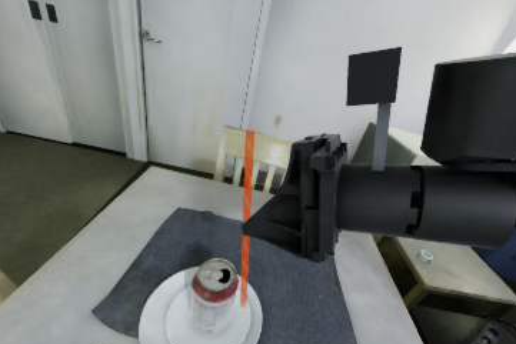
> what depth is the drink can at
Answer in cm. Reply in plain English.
From the viewpoint of this photo, the drink can is 31.9 cm away.
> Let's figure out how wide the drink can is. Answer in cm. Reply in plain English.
The drink can has a width of 6.0 cm.
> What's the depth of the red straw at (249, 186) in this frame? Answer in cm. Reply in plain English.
The picture puts the red straw at (249, 186) at a depth of 22.9 cm.
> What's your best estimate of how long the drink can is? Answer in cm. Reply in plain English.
In real life, the drink can is about 12.2 cm long.
